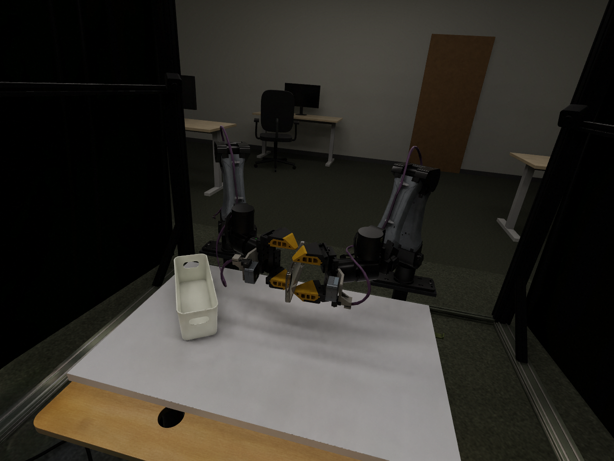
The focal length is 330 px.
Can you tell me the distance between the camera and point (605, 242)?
4.428 ft

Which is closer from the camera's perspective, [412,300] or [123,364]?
[123,364]

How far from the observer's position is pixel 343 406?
0.673m

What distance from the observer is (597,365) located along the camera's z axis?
138.8 cm

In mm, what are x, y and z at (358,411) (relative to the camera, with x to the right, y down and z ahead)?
(105, 368, 665)

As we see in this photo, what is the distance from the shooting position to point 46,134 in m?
1.312

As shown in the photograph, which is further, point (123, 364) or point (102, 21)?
point (102, 21)

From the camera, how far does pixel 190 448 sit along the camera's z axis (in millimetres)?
597

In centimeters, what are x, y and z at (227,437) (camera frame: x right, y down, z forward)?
(-15.1, 39.2, 61.9)

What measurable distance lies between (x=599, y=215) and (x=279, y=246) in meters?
1.480

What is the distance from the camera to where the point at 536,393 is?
1.460 m

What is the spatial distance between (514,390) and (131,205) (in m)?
2.175

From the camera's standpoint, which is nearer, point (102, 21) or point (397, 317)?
point (397, 317)

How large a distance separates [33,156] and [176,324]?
3.301 feet

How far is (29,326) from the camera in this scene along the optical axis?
1.472m

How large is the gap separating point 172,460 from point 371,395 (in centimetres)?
39.9

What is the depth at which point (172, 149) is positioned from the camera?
1932 millimetres

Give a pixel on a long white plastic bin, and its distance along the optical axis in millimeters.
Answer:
[202, 319], 875 millimeters
